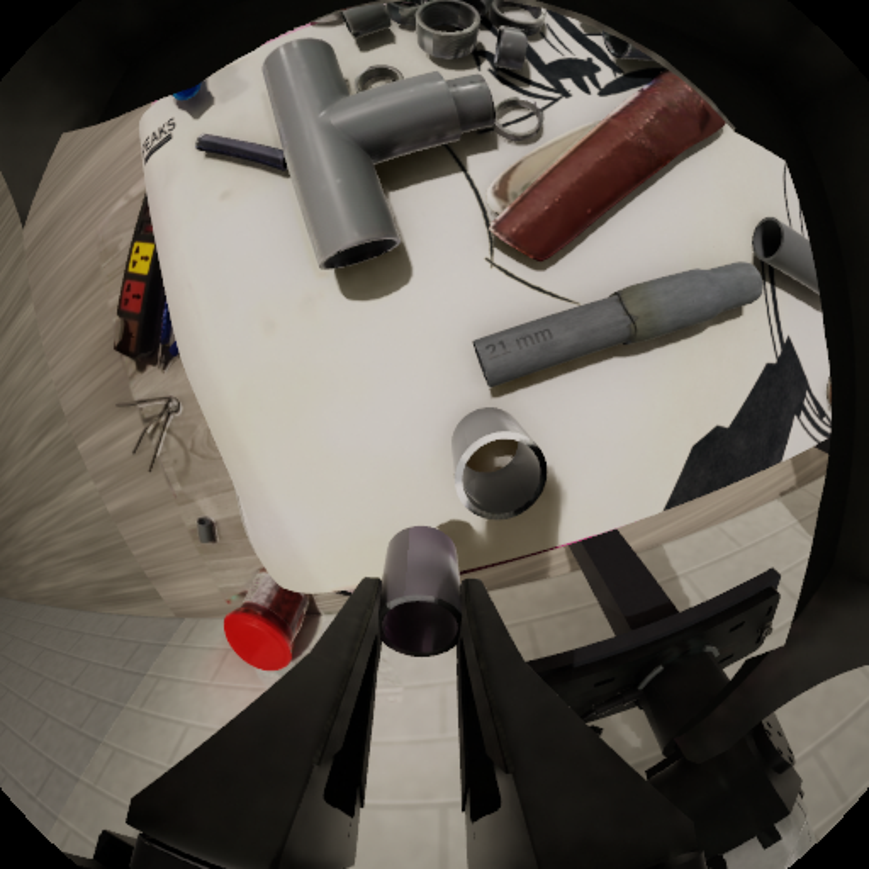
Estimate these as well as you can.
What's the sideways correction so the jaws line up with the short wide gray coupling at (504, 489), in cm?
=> right 3.3
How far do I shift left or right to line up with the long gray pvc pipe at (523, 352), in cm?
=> right 3.7
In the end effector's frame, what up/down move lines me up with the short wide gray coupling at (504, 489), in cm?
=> down 1.3
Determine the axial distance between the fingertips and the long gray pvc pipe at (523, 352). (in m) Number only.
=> 0.077
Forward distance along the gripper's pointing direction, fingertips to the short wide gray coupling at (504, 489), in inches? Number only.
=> 2.5
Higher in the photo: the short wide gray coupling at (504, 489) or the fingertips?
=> the short wide gray coupling at (504, 489)
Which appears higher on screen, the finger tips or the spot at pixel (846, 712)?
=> the finger tips
